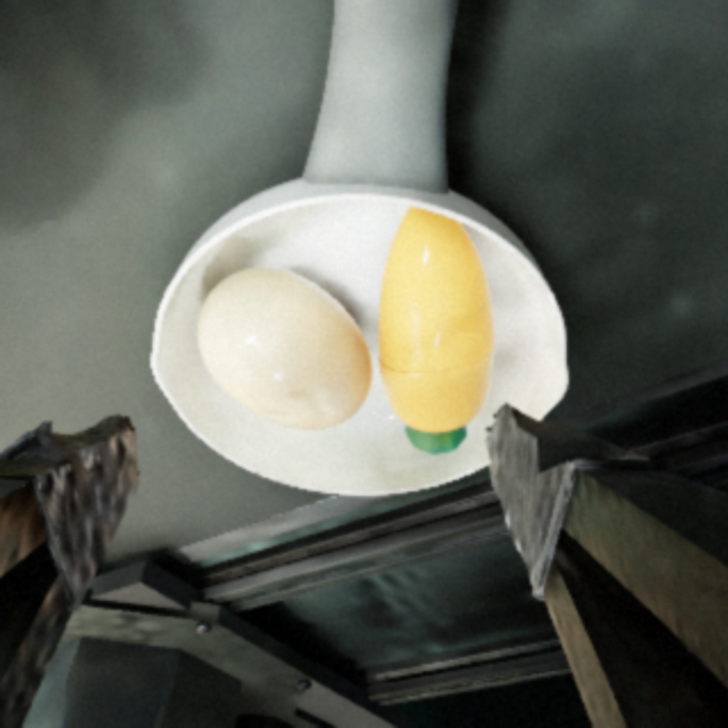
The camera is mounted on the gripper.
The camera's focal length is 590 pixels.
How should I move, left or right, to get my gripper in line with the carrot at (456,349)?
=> Right.
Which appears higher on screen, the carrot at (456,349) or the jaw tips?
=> The carrot at (456,349).
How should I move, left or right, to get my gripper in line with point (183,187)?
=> Left.
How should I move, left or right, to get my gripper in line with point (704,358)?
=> Right.
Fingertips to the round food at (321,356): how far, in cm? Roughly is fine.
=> Approximately 6 cm.
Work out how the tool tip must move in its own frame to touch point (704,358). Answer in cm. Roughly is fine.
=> Right by 13 cm; down by 4 cm; forward by 10 cm.
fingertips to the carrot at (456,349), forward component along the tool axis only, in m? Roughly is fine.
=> Approximately 0.06 m.
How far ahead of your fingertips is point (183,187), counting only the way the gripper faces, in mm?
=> Approximately 85 mm.
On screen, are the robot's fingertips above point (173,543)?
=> Yes.
